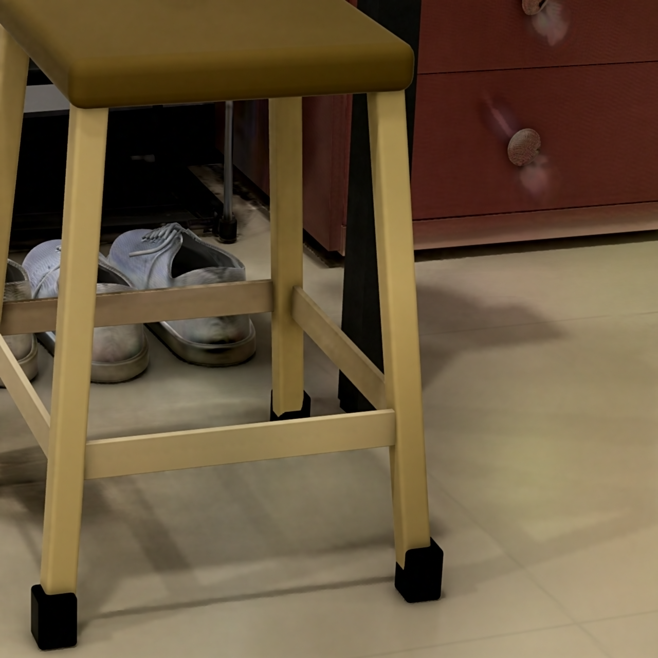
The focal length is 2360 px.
Range to the brown stool at column 89, row 62, in feet?
5.4
Distance from camera to the spot at column 296, row 60: does it exceed 10 ft?
No
Compute the depth of the spot at column 159, row 197 in camera coordinates. In feet, please.
9.0
Checking: how far is the spot at column 337, row 238 from my camera right now, in feet?
8.4
Camera distance of the spot at column 357, row 164, in feet?
7.0
Has the spot at column 453, row 410 got more than 10 ft of space between it and the camera?
No
Estimate, in the real 3D scene, the distance from the spot at column 8, row 123 to the brown stool at column 89, row 62. In feet, please.
0.9
camera to the spot at column 580, row 484 distance pls
In feet, please.
6.9
